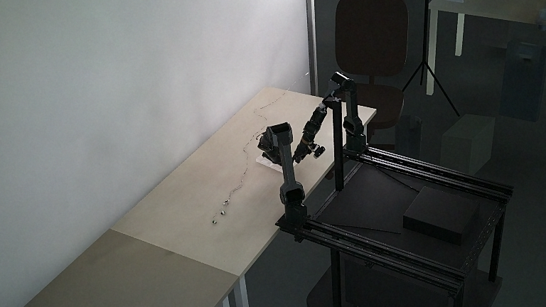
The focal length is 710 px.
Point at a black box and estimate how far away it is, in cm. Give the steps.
Position in the image: (441, 218)
Edge pixels: (410, 205), (473, 225)
Apparent size = √((473 - 410)² + (225 - 205)²) = 66 px
Actual size ≈ 27.4 cm
Depth = focal length × actual size / apparent size = 710 × 27.4 / 66 = 294.8 cm
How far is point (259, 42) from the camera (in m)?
3.997
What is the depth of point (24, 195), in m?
2.726
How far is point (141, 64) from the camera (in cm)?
314.6
